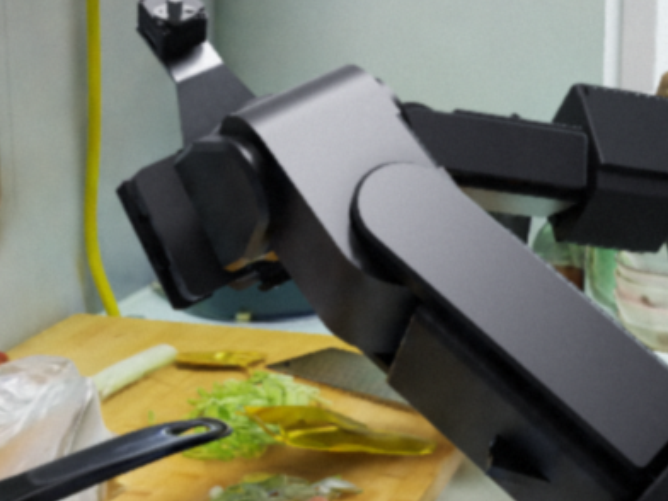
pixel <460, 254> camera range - 0.550 m
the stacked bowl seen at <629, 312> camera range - 1.478 m
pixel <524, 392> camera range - 0.536 m
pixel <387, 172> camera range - 0.563 m
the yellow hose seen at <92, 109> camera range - 1.633 m
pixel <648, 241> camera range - 1.104 m
